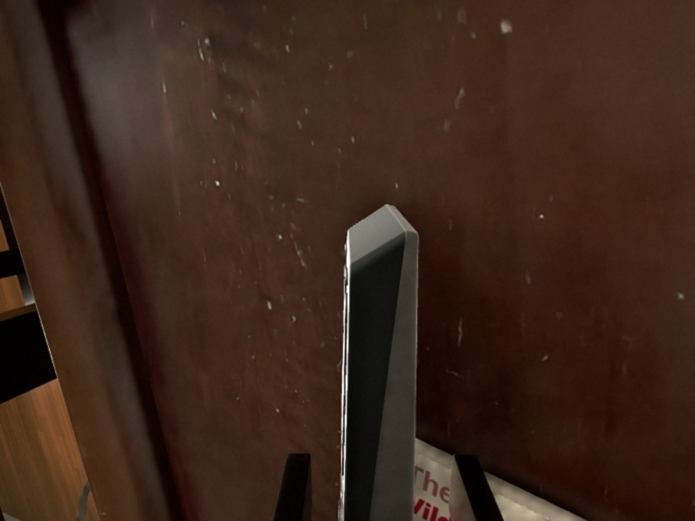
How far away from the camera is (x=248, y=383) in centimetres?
18.2

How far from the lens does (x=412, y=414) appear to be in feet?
0.327

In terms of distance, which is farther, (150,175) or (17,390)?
(17,390)

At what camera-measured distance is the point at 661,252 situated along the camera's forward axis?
10.4 cm

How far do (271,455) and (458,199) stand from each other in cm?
14.5

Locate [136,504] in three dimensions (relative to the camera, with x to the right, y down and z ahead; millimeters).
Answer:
(-113, 130, 214)

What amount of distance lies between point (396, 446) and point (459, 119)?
3.63 inches

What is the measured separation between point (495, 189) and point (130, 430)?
21.1 centimetres

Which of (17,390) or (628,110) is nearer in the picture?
(628,110)

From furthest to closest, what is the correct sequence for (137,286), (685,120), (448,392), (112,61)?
1. (137,286)
2. (112,61)
3. (448,392)
4. (685,120)

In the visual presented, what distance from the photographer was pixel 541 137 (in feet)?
0.360

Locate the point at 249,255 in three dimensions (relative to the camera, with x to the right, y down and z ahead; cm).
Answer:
(-4.0, -0.2, 16.5)

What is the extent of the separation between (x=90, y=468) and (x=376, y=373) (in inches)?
7.97

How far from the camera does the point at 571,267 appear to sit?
0.114 metres

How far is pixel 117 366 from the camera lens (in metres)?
0.202

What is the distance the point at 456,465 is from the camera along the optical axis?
116 millimetres

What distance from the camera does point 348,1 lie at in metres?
0.124
